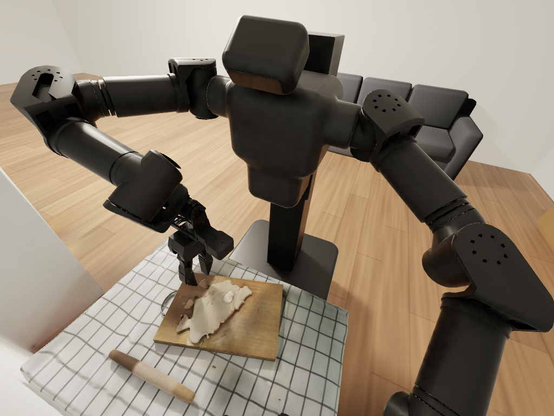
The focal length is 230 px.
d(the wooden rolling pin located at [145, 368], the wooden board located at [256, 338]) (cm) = 25
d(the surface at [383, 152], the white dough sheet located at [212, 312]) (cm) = 57
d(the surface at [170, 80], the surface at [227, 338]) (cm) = 65
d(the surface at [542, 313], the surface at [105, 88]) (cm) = 82
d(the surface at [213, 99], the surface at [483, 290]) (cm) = 64
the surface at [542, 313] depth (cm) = 27
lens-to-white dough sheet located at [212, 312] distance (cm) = 60
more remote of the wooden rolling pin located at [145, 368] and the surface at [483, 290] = wooden rolling pin located at [145, 368]
